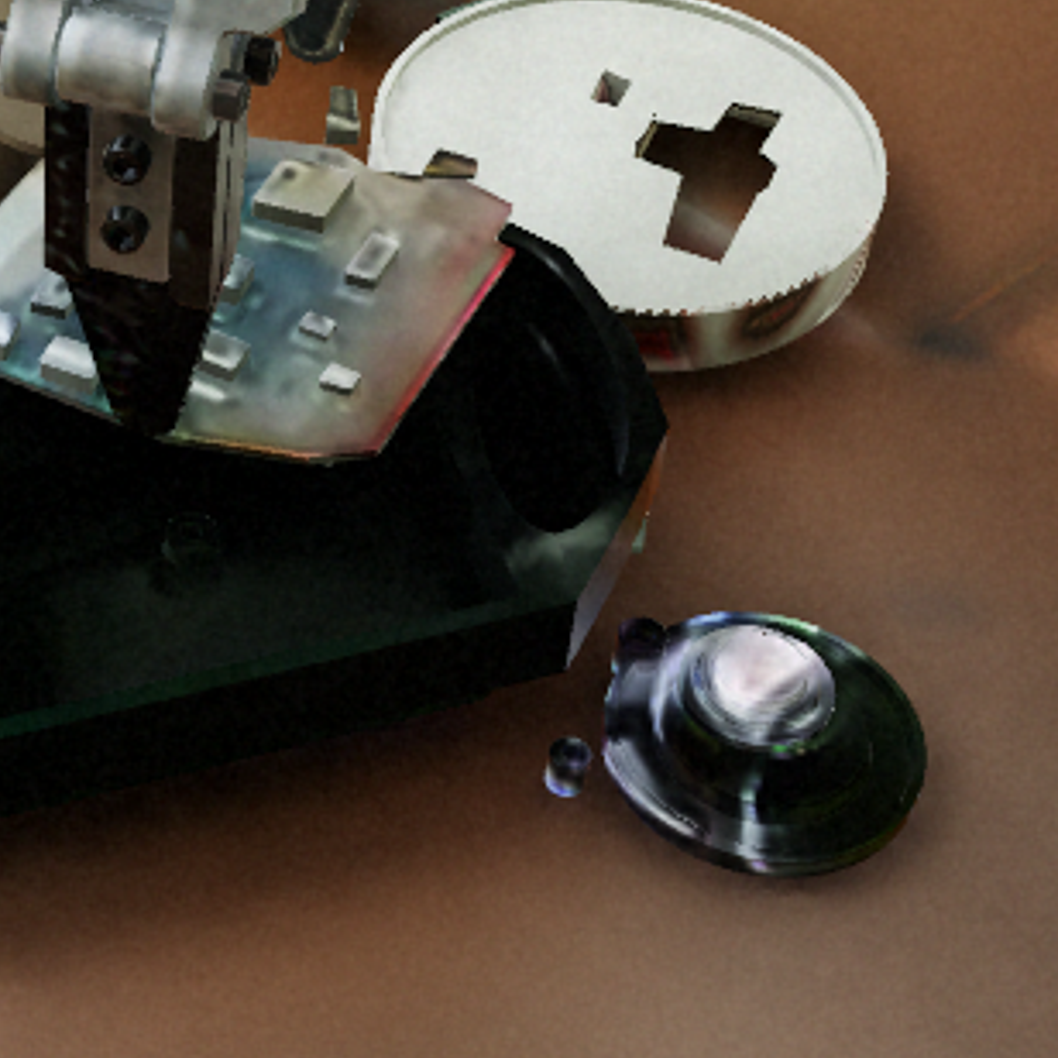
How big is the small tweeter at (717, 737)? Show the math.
Actual size ≈ 4.3 cm
Opposite edges: (601, 718), (923, 771)
Size in the image = √((923 - 601)² + (771 - 718)²) = 326 px
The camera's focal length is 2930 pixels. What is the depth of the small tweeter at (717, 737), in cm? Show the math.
Distance = focal length × actual size / size in the image = 2930 × 4.3 / 326 = 38.6 cm
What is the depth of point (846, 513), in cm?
42.8
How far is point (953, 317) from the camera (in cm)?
45.8
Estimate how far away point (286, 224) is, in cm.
40.9
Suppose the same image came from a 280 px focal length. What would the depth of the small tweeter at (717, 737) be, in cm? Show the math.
Distance = focal length × actual size / size in the image = 280 × 4.3 / 326 = 3.7 cm
